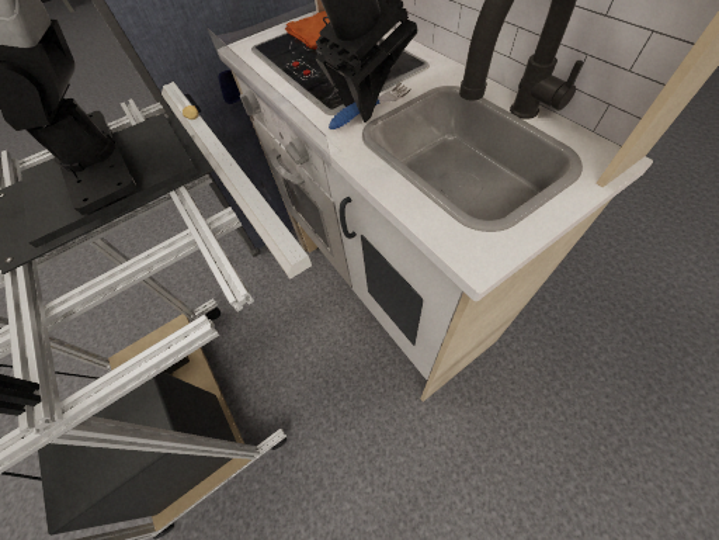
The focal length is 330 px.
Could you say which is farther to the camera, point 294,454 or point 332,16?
point 294,454

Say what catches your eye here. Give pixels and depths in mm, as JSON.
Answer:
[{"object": "blue handled fork", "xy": [346, 117], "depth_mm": 448}, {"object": "oven knob", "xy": [301, 155], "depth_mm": 520}, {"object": "black tap", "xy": [563, 100], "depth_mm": 387}, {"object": "toy oven door", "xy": [325, 222], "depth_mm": 669}]

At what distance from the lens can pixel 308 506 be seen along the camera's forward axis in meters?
0.758

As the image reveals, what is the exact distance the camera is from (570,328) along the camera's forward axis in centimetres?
92.5

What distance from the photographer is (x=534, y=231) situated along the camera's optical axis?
33.9 centimetres

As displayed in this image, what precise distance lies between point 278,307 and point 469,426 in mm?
641

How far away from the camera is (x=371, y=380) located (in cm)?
89.6

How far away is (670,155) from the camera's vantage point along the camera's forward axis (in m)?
1.239

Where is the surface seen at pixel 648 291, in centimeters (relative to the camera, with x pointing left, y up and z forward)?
(-85.5, -6.4, 96.3)

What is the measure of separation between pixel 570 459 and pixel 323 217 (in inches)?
31.44

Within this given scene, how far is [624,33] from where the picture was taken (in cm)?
33.4

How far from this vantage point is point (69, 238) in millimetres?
381

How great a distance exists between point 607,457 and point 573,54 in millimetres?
853

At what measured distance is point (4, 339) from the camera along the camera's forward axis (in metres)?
0.343

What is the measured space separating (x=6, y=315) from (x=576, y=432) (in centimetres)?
177.7

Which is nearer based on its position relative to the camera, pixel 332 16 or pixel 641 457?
pixel 332 16

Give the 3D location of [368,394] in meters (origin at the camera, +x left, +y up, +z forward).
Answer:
(-0.025, -0.335, 0.877)

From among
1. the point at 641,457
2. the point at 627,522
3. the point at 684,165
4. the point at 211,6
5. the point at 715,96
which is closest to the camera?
the point at 211,6
